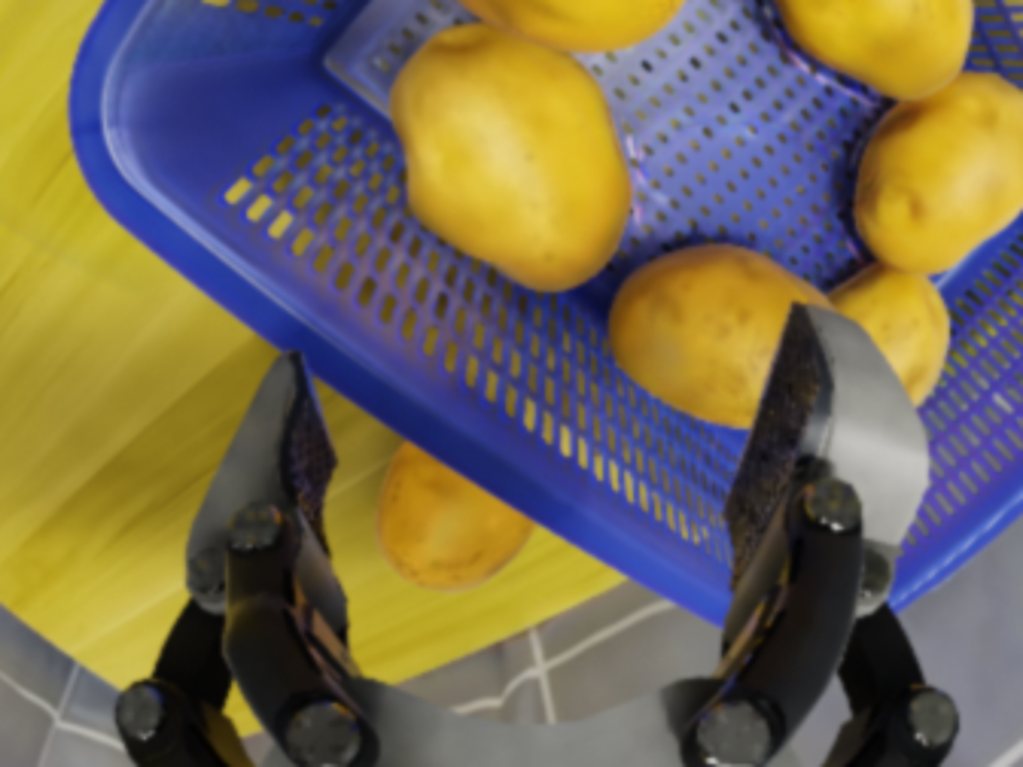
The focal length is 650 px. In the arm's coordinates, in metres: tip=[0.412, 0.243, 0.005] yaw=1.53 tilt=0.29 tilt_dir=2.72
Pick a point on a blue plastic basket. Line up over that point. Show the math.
Blue plastic basket: at (223, 108)
Spot straight below the gripper: (516, 237)
Offset right in the picture ≈ -0.081 m
Offset up in the picture ≈ 0.046 m
Picture right, in the arm's axes = (cos(yaw), sin(yaw)) = (cos(1.53), sin(1.53)) = (0.041, 0.999)
Picture up, in the arm's axes = (-sin(yaw), cos(yaw)) = (-0.999, 0.041)
Move = offset right · picture right + offset up · picture up = -0.081 · (0.041, 0.999) + 0.046 · (-0.999, 0.041) = (-0.049, -0.079) m
New position = tip + move = (0.412, 0.243) + (-0.049, -0.079) = (0.363, 0.164) m
Distance to move = √((-0.049)² + (-0.079)²) = 0.093 m
Lined up already (within 0.02 m)? 0.093 ≥ 0.02, so no
